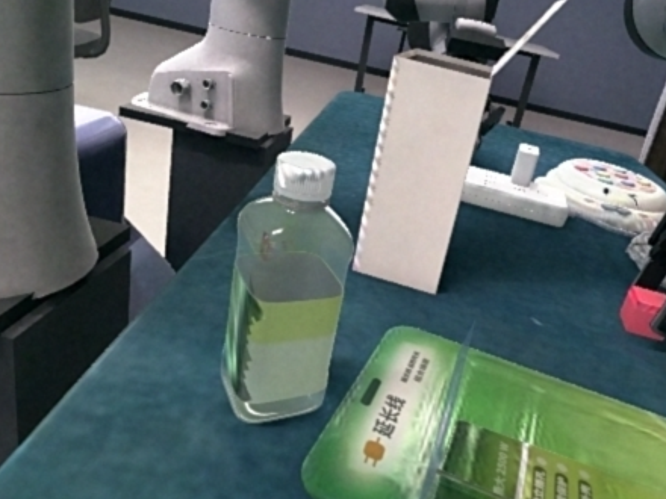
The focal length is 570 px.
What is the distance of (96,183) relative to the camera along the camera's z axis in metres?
0.733

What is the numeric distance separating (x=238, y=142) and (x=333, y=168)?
0.552 m

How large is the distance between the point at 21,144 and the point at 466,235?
458mm

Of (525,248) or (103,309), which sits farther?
(525,248)

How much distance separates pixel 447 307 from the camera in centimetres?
51.7

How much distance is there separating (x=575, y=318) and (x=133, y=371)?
388 mm

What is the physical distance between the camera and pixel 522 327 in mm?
505

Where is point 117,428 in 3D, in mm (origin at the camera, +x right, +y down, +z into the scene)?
(-117, 99, 348)

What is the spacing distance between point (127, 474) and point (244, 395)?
2.67 inches

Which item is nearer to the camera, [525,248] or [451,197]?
[451,197]

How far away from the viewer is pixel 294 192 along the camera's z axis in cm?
30.9

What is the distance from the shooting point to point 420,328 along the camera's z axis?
48.0cm

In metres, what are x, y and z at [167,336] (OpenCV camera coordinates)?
(-0.112, 0.059, 0.426)

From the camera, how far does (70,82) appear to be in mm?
416

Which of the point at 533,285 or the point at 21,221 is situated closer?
the point at 21,221

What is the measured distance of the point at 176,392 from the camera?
0.378m

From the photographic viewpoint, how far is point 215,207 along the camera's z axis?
2.978 ft
